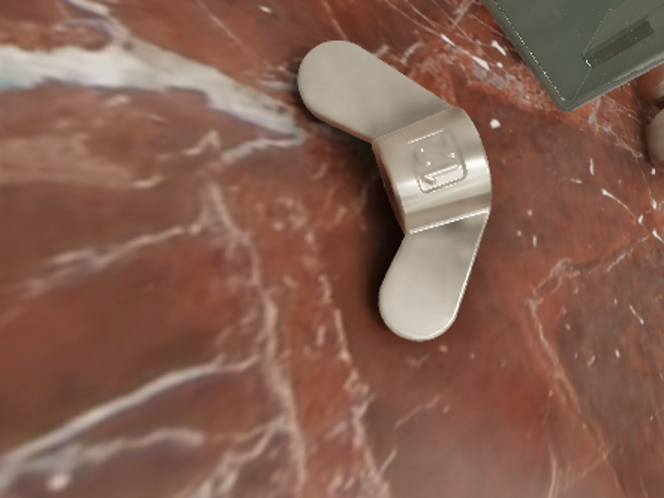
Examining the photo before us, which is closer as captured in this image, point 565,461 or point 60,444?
point 60,444

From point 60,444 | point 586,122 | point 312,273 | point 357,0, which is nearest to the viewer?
point 60,444

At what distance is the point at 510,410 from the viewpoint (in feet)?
0.298

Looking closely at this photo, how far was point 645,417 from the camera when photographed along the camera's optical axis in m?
0.111

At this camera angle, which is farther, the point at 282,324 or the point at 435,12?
the point at 435,12

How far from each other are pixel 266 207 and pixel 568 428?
0.273 feet

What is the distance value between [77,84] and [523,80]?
107 millimetres

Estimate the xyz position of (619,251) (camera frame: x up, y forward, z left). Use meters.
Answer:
(-0.001, 0.128, -0.090)

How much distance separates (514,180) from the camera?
11.3 cm

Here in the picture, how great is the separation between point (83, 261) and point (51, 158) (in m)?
0.014

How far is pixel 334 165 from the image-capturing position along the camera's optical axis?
0.089 meters

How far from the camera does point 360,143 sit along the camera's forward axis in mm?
94

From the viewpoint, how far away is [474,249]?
0.079 meters

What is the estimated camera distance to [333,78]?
86 millimetres

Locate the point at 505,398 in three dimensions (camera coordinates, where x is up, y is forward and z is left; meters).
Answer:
(-0.032, 0.091, -0.039)

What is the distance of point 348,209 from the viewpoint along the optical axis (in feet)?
0.288

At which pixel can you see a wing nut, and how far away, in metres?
[439, 252], 0.079 metres

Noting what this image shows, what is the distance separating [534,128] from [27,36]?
4.27 inches
